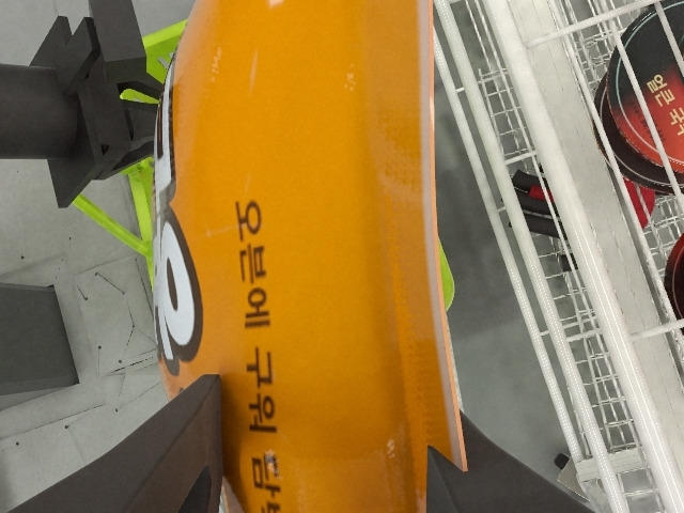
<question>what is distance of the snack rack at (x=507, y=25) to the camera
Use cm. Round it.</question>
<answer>Close to 38 cm.</answer>
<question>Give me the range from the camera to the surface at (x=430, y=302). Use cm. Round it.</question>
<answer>8 cm from the camera.</answer>
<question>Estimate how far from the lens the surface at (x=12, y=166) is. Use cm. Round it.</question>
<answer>89 cm or so.</answer>
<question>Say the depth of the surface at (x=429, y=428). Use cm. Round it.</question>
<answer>I'd estimate 8 cm.</answer>
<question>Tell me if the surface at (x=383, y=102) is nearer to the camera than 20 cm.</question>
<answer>Yes.</answer>
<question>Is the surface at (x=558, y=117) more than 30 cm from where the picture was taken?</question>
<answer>Yes.</answer>
